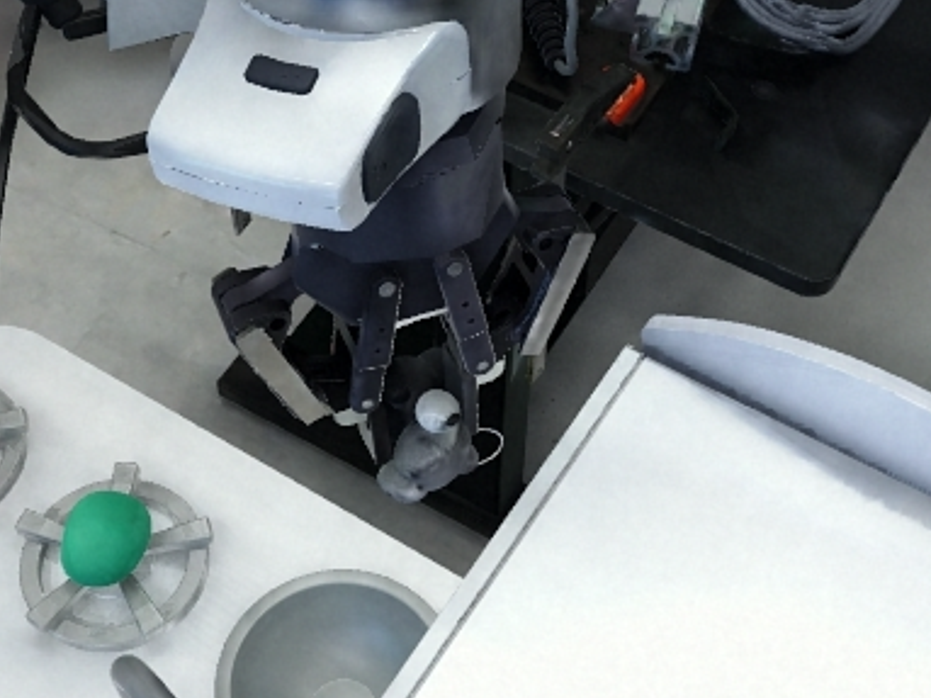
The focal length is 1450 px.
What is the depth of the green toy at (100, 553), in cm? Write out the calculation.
Physical size ≈ 6.9 cm
Edge pixels: (89, 588), (121, 491)
Size in pixels = √((121 − 89)² + (588 − 491)²) = 102 px
Depth = focal length × physical size / size in pixels = 1450 × 6.9 / 102 = 98.1 cm
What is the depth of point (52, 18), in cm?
49.0
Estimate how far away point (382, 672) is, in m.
1.053
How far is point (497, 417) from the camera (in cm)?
136.2
